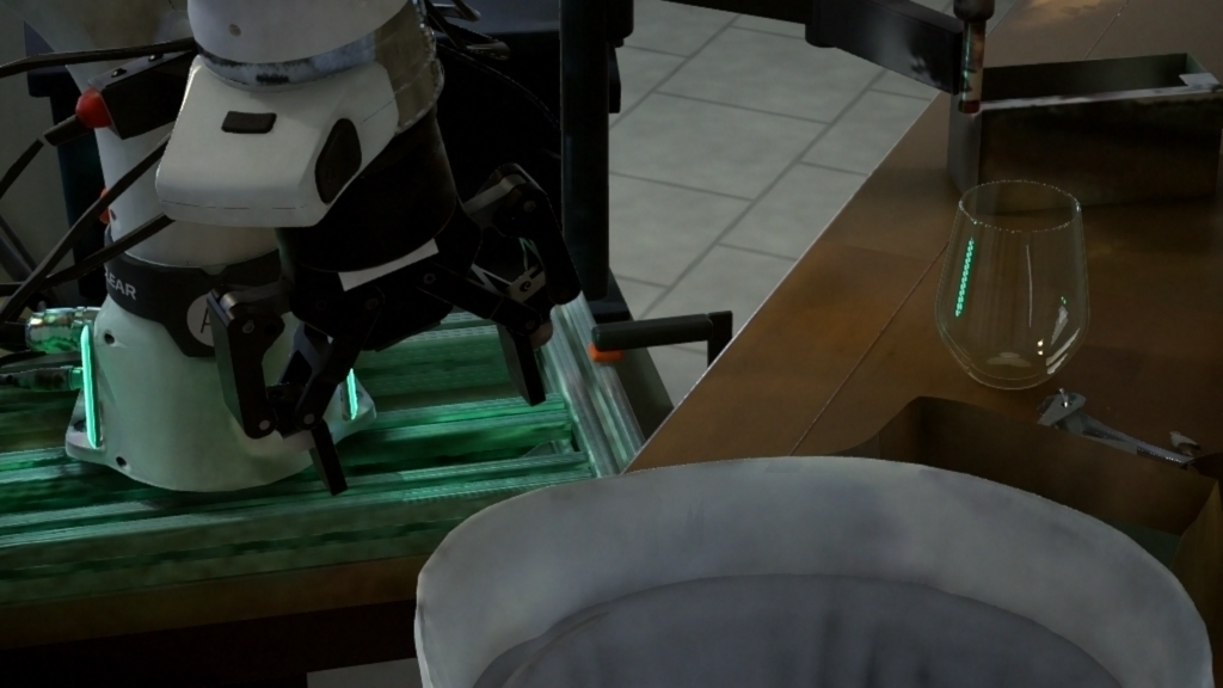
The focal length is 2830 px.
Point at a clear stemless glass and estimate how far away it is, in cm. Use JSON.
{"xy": [1019, 276], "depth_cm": 161.3}
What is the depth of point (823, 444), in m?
1.61
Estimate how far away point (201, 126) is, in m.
1.04
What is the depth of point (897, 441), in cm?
108.8
